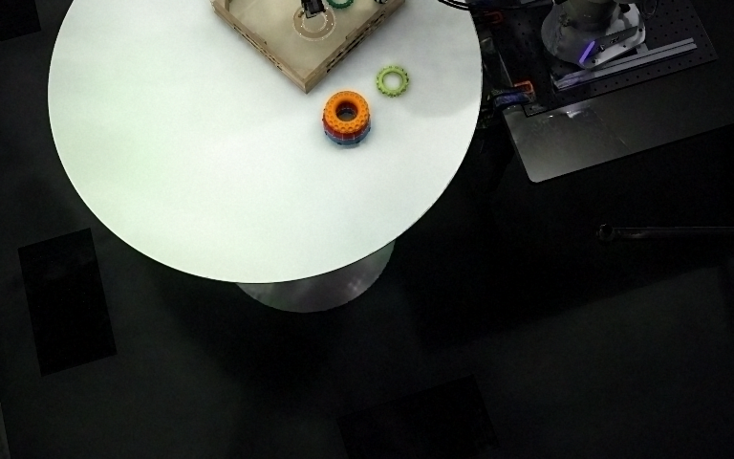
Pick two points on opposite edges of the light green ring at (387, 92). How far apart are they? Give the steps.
Real size ≈ 6.3 cm
Edge pixels: (377, 81), (408, 81)
Size in pixels = 408 − 377 = 31 px
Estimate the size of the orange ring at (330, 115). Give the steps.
Real size ≈ 8.8 cm
Edge pixels: (324, 111), (368, 111)
Size in pixels = 368 − 324 = 44 px
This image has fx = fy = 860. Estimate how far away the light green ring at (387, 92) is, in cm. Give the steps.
Depth = focal length × real size / size in pixels = 860 × 6.3 / 31 = 174.8 cm
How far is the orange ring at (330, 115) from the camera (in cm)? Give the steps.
Depth = focal length × real size / size in pixels = 860 × 8.8 / 44 = 172.0 cm
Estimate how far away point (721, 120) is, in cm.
189.0
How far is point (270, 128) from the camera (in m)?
1.773
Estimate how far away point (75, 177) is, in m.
1.750
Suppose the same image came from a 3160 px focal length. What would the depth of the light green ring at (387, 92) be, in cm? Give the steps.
Depth = focal length × real size / size in pixels = 3160 × 6.3 / 31 = 642.2 cm
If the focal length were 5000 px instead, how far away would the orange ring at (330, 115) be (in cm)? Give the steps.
Depth = focal length × real size / size in pixels = 5000 × 8.8 / 44 = 1000.0 cm
